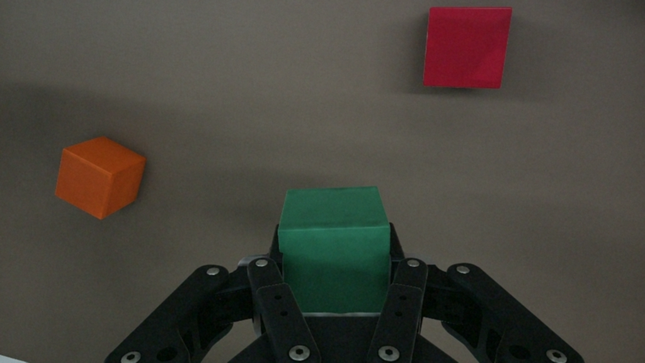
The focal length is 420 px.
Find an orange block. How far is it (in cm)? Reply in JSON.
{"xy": [114, 179], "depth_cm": 36.5}
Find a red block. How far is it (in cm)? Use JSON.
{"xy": [457, 32], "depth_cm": 26.2}
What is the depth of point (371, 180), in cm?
35.9
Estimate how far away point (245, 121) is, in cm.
36.8
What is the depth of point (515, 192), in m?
0.335
